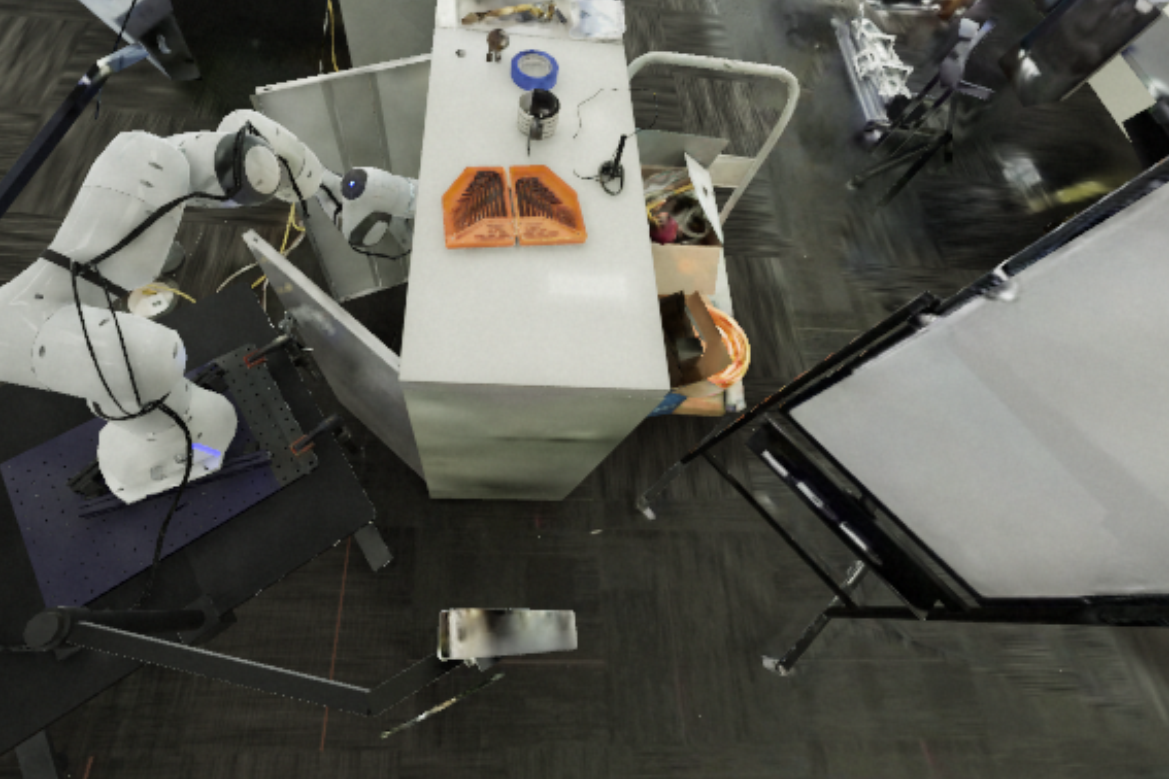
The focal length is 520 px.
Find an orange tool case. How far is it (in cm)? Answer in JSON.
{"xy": [479, 221], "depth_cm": 98.7}
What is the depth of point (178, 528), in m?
0.91
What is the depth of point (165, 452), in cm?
84.1
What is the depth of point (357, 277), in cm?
191.9
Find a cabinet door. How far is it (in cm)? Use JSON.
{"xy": [351, 334], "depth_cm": 95.3}
